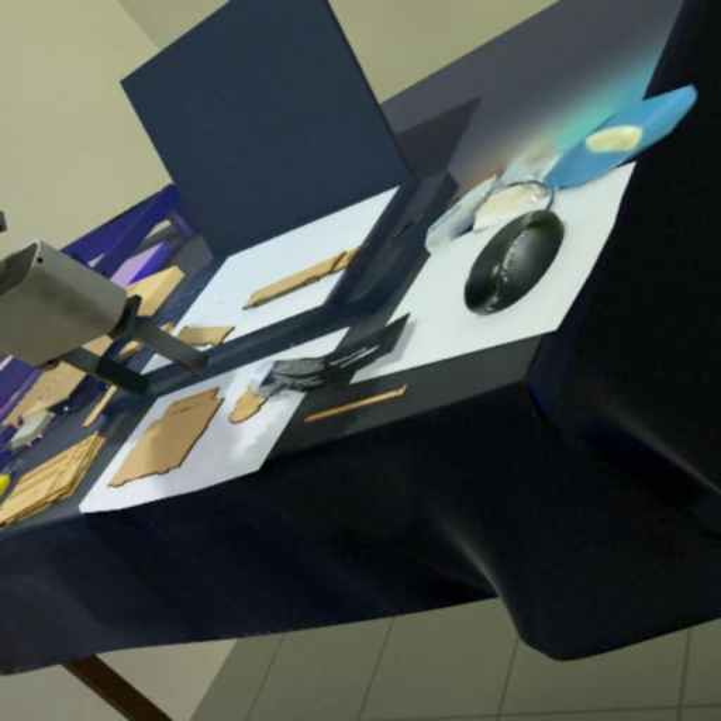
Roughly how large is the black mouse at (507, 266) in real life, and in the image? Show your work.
True size ≈ 9.4 cm
Opposite edges: (467, 307), (558, 216)
Apparent size = sqrt((558 - 467)^2 + (307 - 216)^2) = 129 px
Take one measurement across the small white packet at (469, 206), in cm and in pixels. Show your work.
True size ≈ 8.8 cm
Opposite edges: (427, 249), (498, 178)
Apparent size = sqrt((498 - 427)^2 + (249 - 178)^2) = 100 px
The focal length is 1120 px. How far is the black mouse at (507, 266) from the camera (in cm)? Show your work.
Depth = focal length * true size / apparent size = 1120 * 9.4 / 129 = 81.6 cm
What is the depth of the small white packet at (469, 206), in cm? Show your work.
Depth = focal length * true size / apparent size = 1120 * 8.8 / 100 = 98.6 cm
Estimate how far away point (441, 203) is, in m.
1.003
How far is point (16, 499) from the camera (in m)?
1.190
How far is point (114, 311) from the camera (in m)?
0.937
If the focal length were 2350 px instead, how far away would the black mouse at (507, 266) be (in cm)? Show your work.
Depth = focal length * true size / apparent size = 2350 * 9.4 / 129 = 171.2 cm
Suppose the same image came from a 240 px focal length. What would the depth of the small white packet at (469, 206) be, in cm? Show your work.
Depth = focal length * true size / apparent size = 240 * 8.8 / 100 = 21.1 cm
